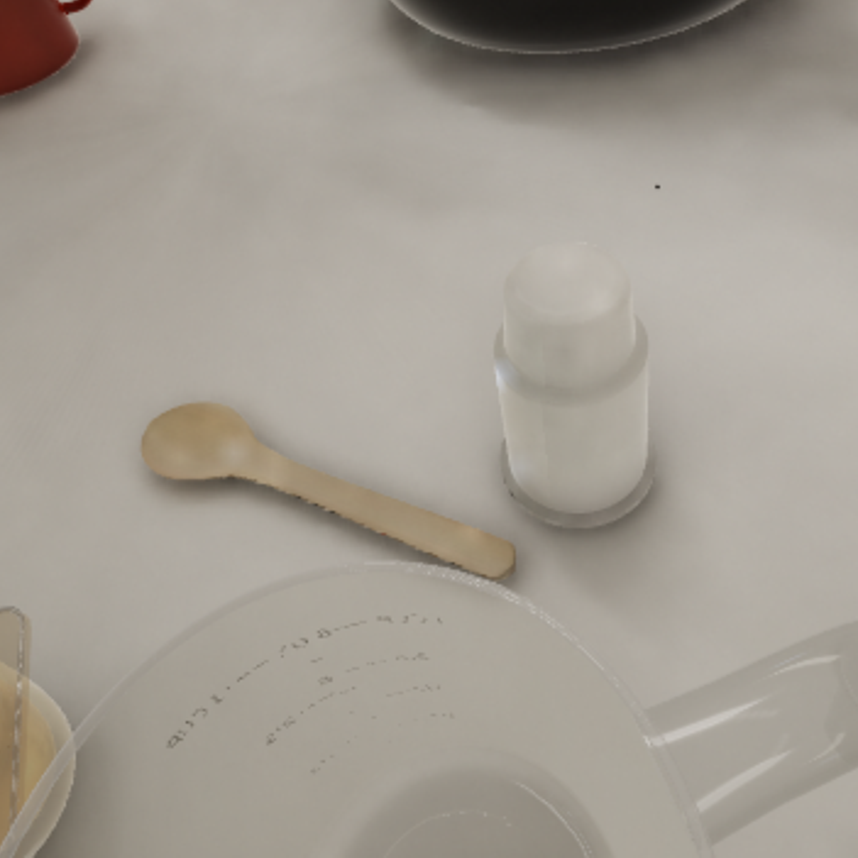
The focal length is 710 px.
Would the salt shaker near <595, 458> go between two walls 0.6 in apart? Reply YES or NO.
NO
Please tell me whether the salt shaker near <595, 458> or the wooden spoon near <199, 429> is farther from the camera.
the wooden spoon
